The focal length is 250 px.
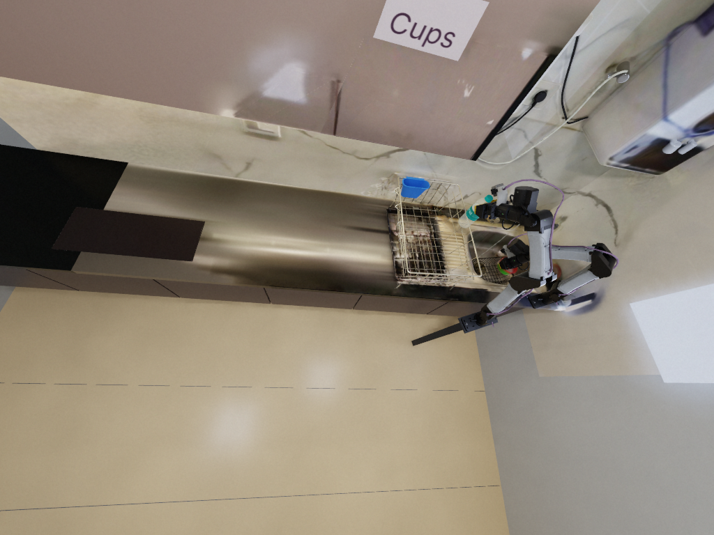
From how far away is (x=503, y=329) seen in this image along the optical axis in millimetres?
1897

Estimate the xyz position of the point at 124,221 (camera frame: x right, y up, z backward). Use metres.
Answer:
(-1.083, 0.216, -1.176)

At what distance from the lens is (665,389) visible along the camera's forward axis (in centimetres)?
101.8

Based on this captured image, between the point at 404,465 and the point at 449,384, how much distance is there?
65.1 cm

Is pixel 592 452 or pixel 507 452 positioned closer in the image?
pixel 592 452

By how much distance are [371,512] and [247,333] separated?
1.421 m

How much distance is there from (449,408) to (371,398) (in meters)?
0.616

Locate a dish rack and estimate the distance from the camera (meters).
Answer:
(411,239), 1.367 meters

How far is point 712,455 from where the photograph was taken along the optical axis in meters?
0.887

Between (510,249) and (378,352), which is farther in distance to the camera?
(378,352)

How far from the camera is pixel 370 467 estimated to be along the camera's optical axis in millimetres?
1687

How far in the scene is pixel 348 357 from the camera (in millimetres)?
1944

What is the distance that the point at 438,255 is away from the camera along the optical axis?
4.633ft

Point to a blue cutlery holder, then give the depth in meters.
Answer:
[413,186], 1.356 meters

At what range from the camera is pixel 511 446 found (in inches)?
68.07

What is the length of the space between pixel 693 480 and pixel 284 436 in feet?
6.212

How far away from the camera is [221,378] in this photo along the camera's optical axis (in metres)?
1.734

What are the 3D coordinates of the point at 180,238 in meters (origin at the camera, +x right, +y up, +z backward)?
(-0.834, 0.137, -1.192)

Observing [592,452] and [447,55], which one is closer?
[447,55]
